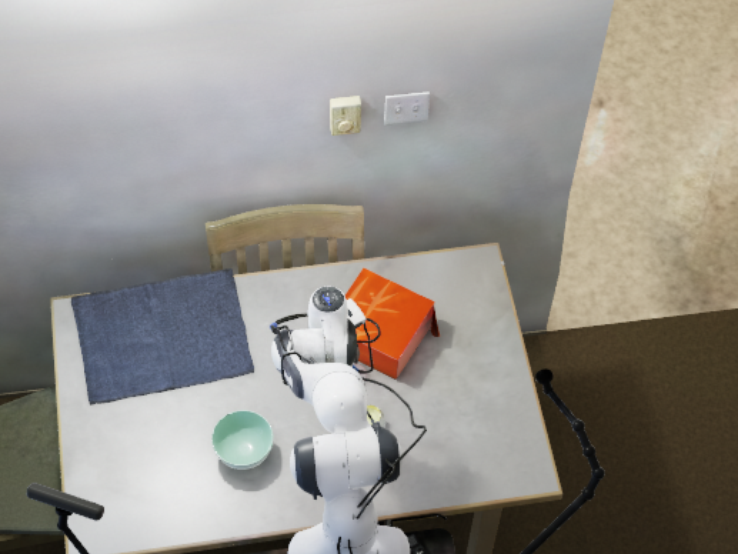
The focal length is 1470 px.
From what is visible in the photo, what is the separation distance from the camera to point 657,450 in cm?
451.3

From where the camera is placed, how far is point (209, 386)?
3749 mm

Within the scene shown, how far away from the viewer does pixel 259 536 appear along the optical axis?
11.584 ft

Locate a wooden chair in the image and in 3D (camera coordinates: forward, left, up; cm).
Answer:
(306, 217), at (389.7, 16.6, 15.7)

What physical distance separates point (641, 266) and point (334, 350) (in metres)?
1.99

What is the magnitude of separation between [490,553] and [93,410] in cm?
120.7

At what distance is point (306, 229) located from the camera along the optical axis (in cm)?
392.7

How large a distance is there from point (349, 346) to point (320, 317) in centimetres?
8.7

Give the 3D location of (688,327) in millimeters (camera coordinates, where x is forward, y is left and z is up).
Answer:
(4755, -1035, -164)

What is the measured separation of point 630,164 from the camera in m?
5.11

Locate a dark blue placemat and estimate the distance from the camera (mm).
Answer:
(201,307), 3871 mm

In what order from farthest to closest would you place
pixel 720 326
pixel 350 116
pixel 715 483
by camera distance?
pixel 720 326
pixel 715 483
pixel 350 116

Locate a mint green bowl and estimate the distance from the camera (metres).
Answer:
(231, 431), 3.659 metres

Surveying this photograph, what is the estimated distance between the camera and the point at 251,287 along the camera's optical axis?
3.91 meters

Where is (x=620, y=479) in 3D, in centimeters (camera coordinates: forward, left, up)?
(445.9, -76.4, -61.4)

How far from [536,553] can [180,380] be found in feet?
4.12

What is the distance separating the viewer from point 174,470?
3.62m

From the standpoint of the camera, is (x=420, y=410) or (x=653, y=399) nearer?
(x=420, y=410)

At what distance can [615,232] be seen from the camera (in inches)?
195.09

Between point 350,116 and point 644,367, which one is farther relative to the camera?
point 644,367
